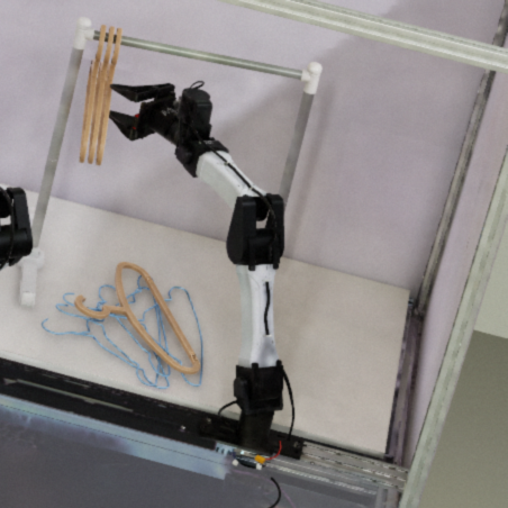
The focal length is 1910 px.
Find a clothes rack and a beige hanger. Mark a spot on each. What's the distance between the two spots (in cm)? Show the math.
Clothes rack: pixel (28, 265), depth ≈ 404.5 cm
Beige hanger: pixel (192, 355), depth ≈ 387.2 cm
Difference across the image ≈ 39.5 cm
Depth difference = 404.5 - 387.2 = 17.3 cm
Straight-line distance = √(difference across the image² + depth difference²) = √(39.5² + 17.3²) = 43.1 cm
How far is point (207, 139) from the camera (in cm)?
377.5
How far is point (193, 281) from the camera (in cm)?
417.9
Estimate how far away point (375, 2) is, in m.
4.06
